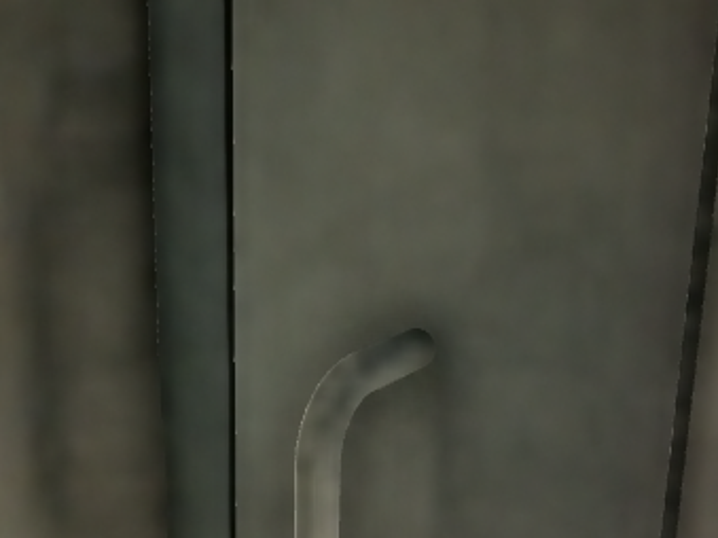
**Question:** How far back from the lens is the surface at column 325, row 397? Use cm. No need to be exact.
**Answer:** 12 cm.

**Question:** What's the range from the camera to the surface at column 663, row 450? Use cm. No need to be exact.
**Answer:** 13 cm.

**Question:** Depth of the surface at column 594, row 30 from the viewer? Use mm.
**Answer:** 122 mm.

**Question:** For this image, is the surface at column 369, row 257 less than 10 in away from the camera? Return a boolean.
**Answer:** True

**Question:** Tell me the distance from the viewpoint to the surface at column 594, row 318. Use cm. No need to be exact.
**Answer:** 13 cm.

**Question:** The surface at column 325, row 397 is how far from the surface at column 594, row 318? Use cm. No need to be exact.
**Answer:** 4 cm.

